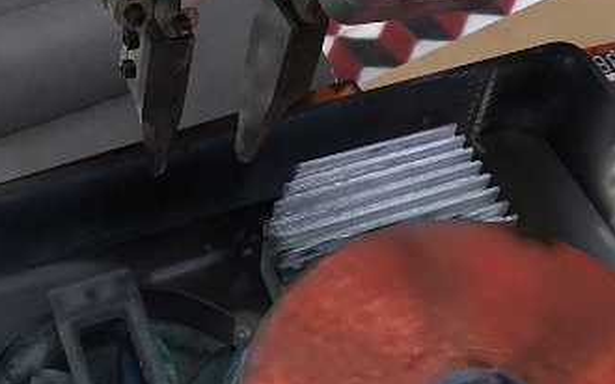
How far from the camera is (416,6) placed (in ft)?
0.582

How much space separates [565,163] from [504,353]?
130 millimetres

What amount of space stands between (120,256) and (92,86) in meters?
0.561

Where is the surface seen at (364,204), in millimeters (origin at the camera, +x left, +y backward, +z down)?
(-22, -363, 5)

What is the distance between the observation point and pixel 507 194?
40.9 centimetres

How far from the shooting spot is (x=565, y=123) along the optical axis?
41.6 centimetres

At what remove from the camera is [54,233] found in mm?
352

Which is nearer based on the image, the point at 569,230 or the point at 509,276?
the point at 509,276

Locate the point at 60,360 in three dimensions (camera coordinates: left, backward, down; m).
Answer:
(0.091, -0.341, 0.062)

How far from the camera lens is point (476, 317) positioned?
328 mm

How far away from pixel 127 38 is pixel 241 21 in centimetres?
77.5

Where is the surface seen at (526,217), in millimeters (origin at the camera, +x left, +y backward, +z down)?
(-94, -404, 11)

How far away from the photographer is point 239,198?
1.260 ft

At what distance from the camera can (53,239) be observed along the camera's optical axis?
1.161ft

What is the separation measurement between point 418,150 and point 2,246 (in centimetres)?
16.4

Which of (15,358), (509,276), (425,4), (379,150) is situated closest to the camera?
(425,4)

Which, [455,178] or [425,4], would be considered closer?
[425,4]

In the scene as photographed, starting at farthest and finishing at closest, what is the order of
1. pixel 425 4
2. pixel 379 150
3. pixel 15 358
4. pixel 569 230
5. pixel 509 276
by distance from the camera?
pixel 569 230, pixel 379 150, pixel 509 276, pixel 15 358, pixel 425 4

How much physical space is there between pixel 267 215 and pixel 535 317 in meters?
0.118

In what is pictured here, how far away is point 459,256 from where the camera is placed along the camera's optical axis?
0.342 metres

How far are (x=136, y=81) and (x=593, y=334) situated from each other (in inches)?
7.18

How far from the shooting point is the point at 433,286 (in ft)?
1.092
